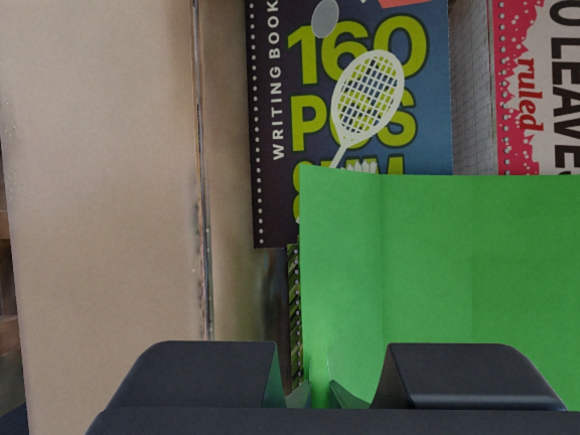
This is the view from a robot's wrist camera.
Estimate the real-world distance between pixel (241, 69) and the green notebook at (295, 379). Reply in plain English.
It comes to 0.226 m.
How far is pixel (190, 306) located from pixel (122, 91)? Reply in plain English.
Roughly 0.126 m in a straight line.
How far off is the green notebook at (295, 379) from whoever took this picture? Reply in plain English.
0.237 m or so.
